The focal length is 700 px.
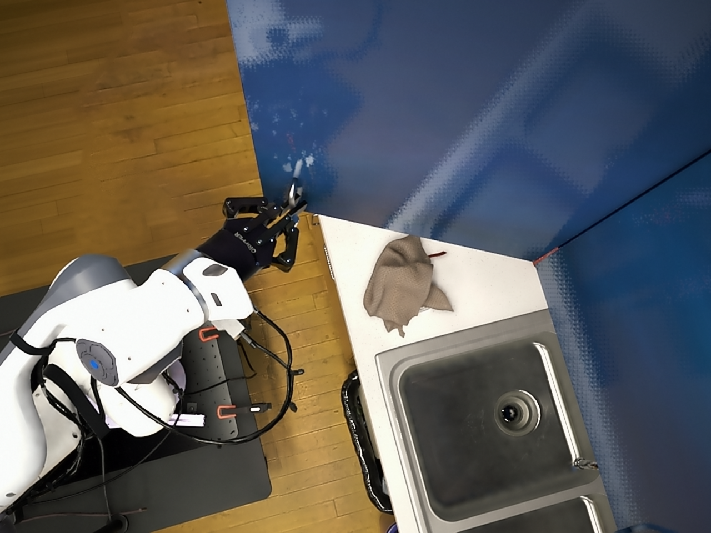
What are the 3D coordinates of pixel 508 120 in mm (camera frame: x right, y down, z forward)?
(141, -134, 644)

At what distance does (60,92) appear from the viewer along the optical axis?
2594 mm

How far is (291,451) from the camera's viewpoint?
2.396m

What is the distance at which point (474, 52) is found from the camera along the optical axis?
0.544 meters

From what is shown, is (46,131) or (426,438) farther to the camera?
(46,131)

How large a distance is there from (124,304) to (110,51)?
212.8cm

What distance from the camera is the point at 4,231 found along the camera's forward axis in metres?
2.477

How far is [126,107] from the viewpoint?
2.601 meters

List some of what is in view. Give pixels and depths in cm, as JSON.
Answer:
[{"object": "brown towel", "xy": [399, 259], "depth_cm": 162.5}]

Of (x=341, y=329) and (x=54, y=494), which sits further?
(x=341, y=329)

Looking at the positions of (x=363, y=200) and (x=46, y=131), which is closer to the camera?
(x=363, y=200)

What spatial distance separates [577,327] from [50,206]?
2.093 metres

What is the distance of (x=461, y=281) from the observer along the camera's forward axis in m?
1.666

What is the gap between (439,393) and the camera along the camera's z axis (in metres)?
1.733

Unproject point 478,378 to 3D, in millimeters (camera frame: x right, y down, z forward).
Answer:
(307, 281, 1748)

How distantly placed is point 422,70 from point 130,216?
2.117m

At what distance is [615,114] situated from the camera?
592 mm

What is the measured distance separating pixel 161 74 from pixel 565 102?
231.4 cm
